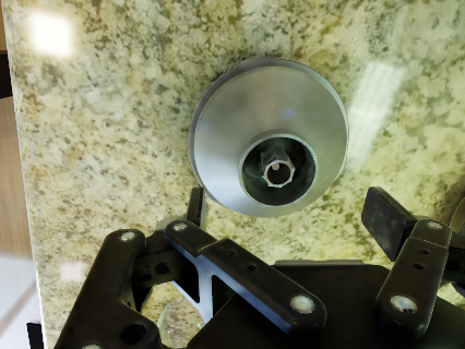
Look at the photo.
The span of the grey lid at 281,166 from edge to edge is 130 millimeters.
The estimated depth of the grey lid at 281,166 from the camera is 225 millimeters.
